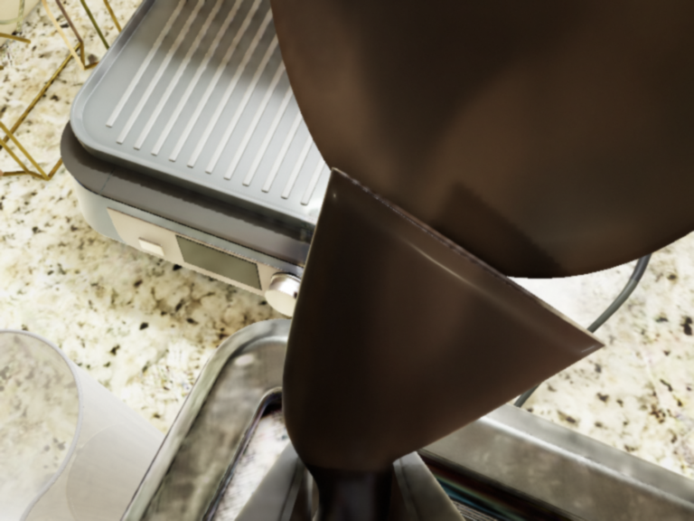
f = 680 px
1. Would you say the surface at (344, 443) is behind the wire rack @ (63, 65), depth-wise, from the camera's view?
no
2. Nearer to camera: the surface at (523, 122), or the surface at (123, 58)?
the surface at (523, 122)
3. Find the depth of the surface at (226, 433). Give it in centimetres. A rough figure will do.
~28 cm
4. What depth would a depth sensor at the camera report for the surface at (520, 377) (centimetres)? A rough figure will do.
~9 cm
